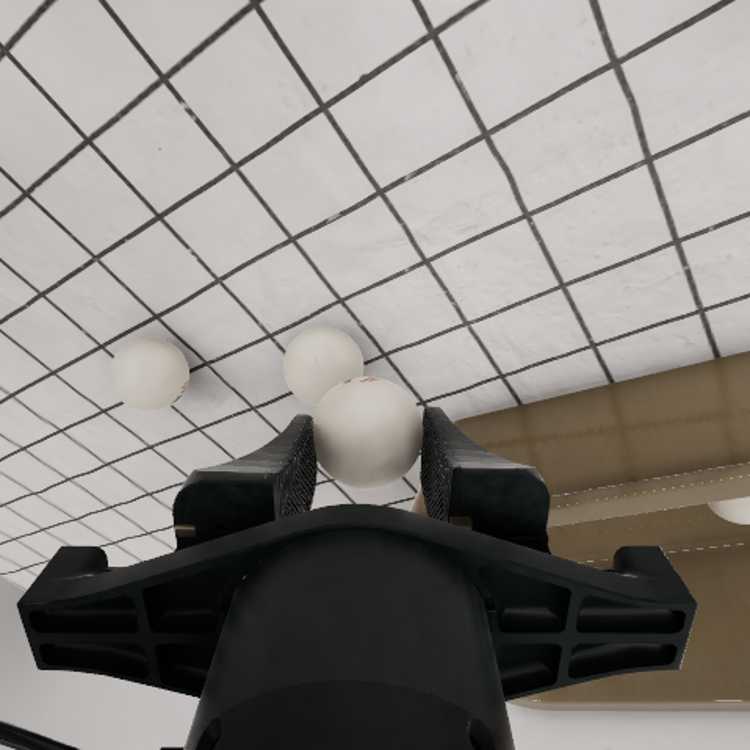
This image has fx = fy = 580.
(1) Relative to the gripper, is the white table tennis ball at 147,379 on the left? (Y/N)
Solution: Y
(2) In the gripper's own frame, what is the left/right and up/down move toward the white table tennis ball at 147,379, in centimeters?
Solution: left 11.3 cm and down 1.3 cm
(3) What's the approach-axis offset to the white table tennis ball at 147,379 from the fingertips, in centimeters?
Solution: ~8.2 cm
